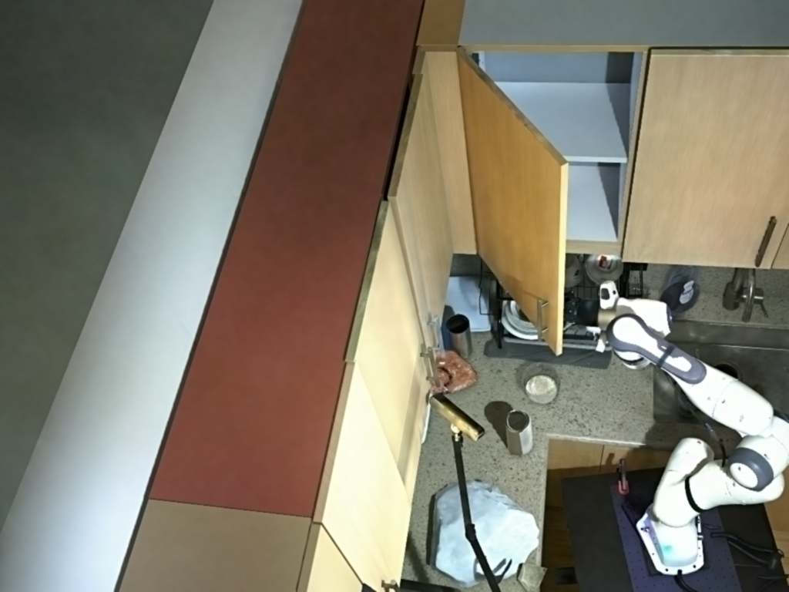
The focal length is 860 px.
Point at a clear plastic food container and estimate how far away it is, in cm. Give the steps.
Location: (532, 369)
Edge pixels: (527, 367), (556, 396)
Size in the image = sqrt((556 - 527)^2 + (396 - 367)^2) = 41 px
Physical size ≈ 14.1 cm
Depth = focal length * physical size / size in the image = 860 * 14.1 / 41 = 295.8 cm
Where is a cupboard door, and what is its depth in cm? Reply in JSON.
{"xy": [515, 190], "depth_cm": 198.3}
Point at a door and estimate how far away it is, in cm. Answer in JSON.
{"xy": [388, 325], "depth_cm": 176.5}
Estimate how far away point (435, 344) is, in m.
2.356
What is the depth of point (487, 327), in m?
3.050
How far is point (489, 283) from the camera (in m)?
3.150
